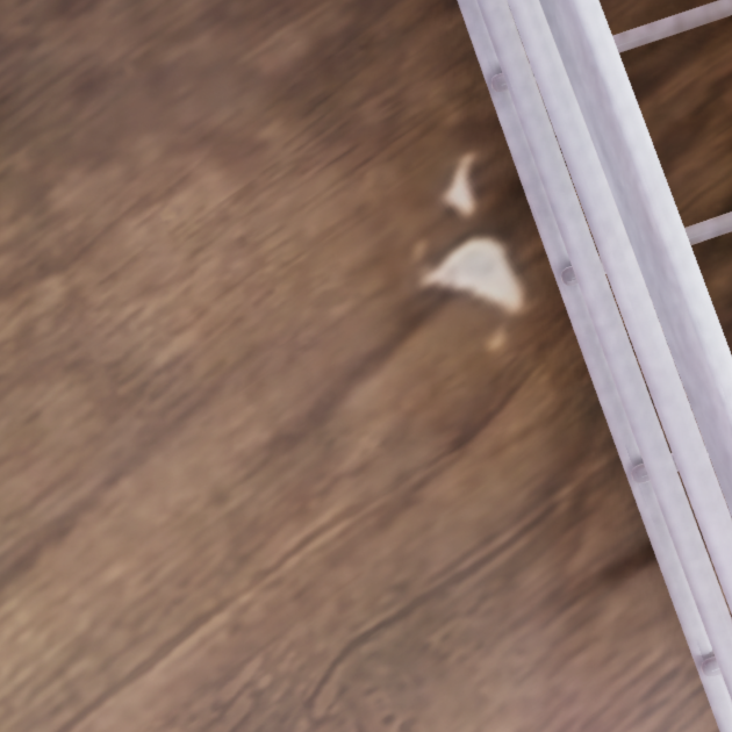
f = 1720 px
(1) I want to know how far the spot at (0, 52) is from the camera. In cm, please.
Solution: The spot at (0, 52) sits about 26.2 cm away.
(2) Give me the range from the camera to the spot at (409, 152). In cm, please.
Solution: Somewhere near 26.8 cm.
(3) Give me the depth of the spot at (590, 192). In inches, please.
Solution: It's about 7.4 in away.
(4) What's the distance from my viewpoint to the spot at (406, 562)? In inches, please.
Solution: That's 10.4 in.
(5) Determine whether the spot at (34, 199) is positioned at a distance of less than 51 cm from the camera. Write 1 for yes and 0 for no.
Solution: 1
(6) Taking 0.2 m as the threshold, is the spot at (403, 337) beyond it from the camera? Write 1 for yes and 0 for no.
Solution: 1
